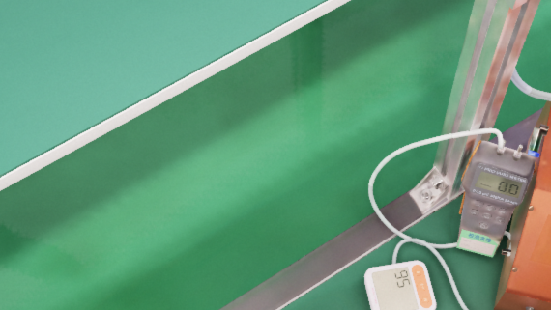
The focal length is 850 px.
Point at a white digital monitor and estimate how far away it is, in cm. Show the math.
Location: (389, 301)
Endpoints: (368, 297), (430, 285)
Apparent span = sqrt((430 - 368)^2 + (297 - 285)^2) = 63 px
Physical span: about 8.0 cm
Distance = focal length * physical span / apparent span = 850 * 8.0 / 63 = 107.9 cm
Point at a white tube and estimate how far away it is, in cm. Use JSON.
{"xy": [480, 132], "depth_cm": 93.7}
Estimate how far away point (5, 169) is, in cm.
48.2
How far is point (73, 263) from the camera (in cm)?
106.5
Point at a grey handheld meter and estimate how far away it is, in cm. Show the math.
Location: (505, 178)
Endpoints: (462, 184), (515, 207)
Apparent span = sqrt((515 - 462)^2 + (207 - 184)^2) = 58 px
Physical span: about 6.8 cm
Distance = focal length * physical span / apparent span = 850 * 6.8 / 58 = 99.7 cm
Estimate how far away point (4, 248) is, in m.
1.068
